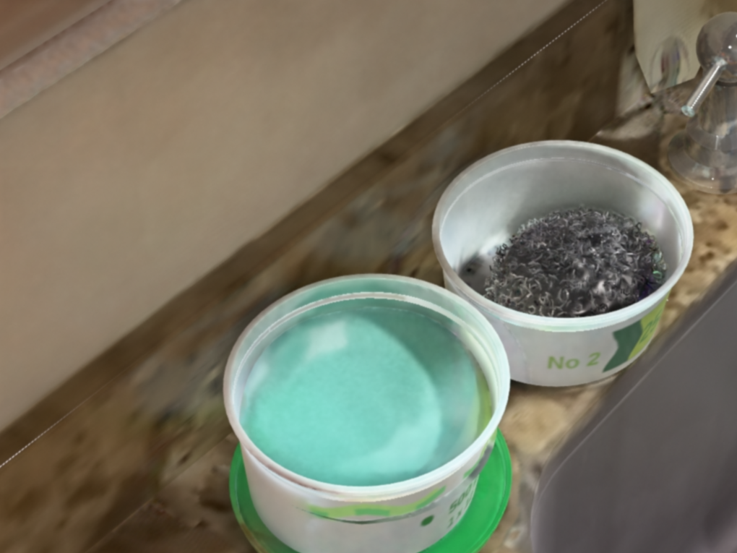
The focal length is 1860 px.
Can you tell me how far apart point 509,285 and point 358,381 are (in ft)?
0.298

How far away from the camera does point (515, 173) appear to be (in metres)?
0.858

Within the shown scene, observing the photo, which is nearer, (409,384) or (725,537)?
(409,384)

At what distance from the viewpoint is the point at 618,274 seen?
81.5 cm

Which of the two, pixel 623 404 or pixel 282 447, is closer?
pixel 282 447

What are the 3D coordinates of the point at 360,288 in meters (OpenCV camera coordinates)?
(-0.003, 0.005, 0.782)

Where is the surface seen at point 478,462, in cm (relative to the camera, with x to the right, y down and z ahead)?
(4.4, 7.4, 74.4)

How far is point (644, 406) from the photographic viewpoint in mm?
869

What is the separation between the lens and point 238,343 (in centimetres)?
75.5

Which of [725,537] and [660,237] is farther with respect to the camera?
[725,537]

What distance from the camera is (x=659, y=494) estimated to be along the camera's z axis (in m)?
0.949

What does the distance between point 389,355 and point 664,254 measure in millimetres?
145

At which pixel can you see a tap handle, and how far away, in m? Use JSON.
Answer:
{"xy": [722, 44], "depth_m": 0.854}

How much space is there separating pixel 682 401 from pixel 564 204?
4.68 inches

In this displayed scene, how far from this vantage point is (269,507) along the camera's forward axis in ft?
2.457

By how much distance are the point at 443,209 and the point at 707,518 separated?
31.0 centimetres

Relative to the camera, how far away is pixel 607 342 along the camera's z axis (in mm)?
798

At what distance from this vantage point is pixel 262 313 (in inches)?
30.15
